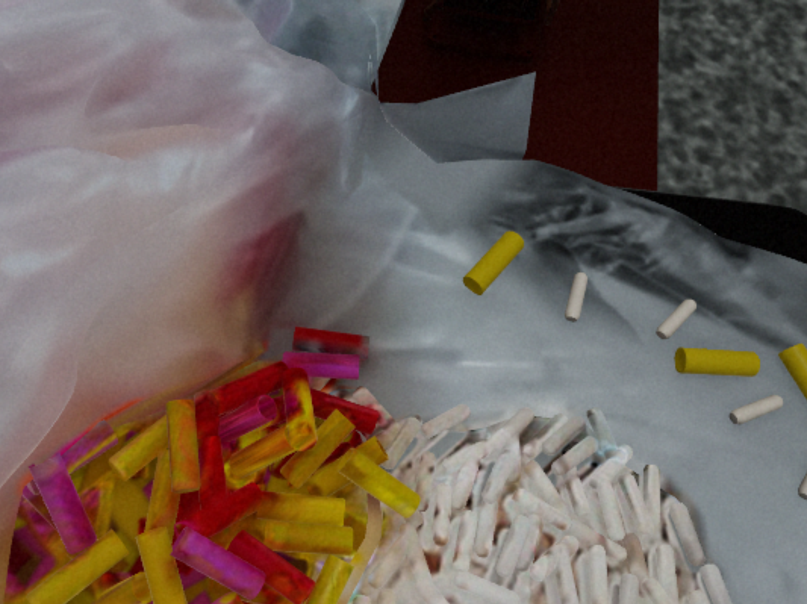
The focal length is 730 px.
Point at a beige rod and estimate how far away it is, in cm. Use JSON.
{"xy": [567, 435], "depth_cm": 40.8}
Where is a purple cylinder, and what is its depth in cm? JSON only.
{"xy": [190, 554], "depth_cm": 33.3}
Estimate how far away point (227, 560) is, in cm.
33.8
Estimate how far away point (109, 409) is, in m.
0.353
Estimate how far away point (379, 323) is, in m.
0.444
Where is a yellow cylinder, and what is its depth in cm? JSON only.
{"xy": [161, 504], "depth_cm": 35.5}
